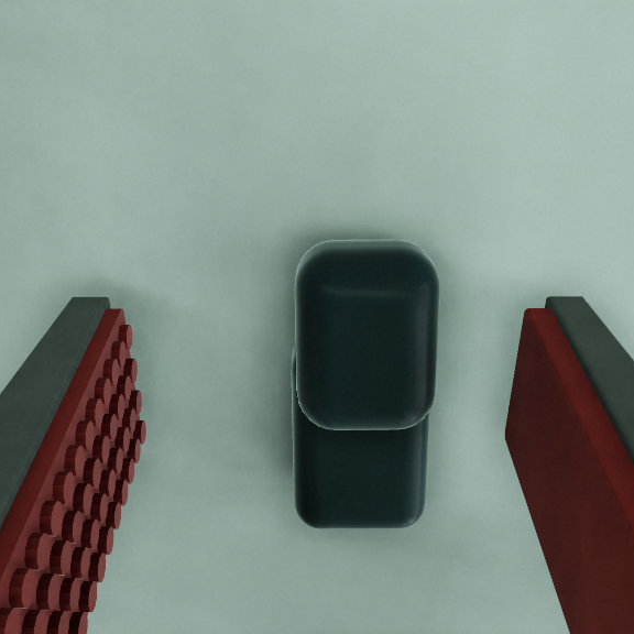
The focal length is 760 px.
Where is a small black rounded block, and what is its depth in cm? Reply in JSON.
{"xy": [381, 445], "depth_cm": 10.6}
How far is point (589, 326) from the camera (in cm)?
9.0
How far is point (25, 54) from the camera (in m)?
0.10
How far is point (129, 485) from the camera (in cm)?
12.4
